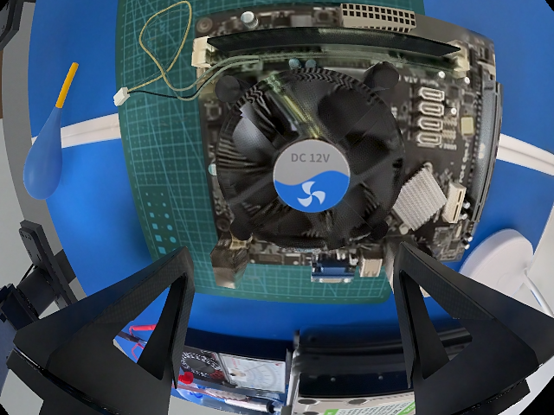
(1) How much is the distance from the blue teardrop-shaped bulb at pixel (x=48, y=162) to the analog multimeter at pixel (x=234, y=367) in cm? Answer in JSON.
Solution: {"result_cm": 28.7}
(2) Would you say the black rectangular slab at pixel (x=321, y=334) lies more than 40 centimeters from where the camera is? Answer in JSON.
Solution: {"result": false}
(3) Which is farther from the spot the photo was taken from, pixel (x=402, y=329) or pixel (x=143, y=95)? Answer in JSON.
Solution: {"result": "pixel (x=143, y=95)"}
(4) does the blue teardrop-shaped bulb at pixel (x=48, y=162) sit closer to the lens than the analog multimeter at pixel (x=234, y=367) does
Answer in JSON.
Solution: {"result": true}
(5) Now determine: pixel (x=431, y=295) or the motherboard at pixel (x=299, y=169), which is farther from the camera? Answer in JSON.
Solution: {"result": "motherboard at pixel (x=299, y=169)"}
(6) Give me the depth of pixel (x=396, y=414). (in cm) Answer in JSON.
Solution: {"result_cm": 15.8}
